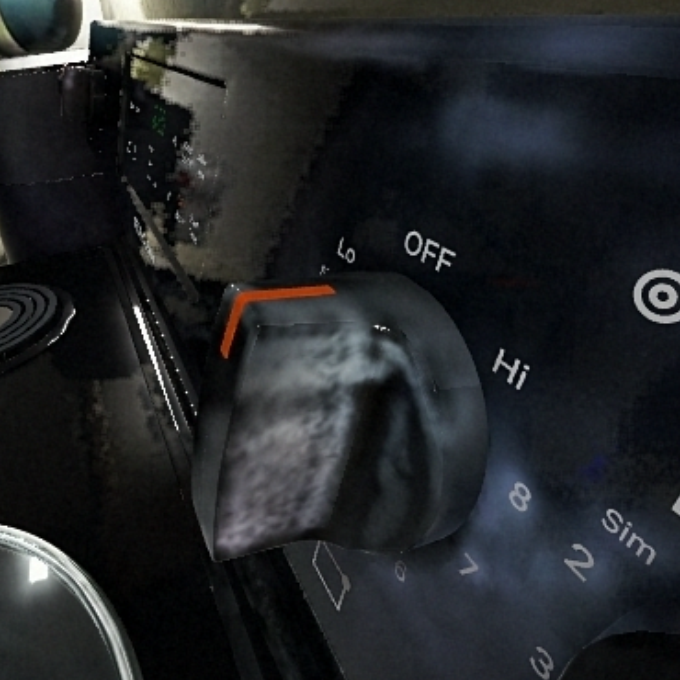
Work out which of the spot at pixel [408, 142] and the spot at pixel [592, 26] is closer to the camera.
spot at pixel [592, 26]
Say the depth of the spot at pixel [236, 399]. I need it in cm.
7.1
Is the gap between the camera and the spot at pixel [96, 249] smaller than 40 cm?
No
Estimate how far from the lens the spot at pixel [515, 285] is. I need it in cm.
7.3
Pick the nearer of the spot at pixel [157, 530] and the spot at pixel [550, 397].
spot at pixel [550, 397]
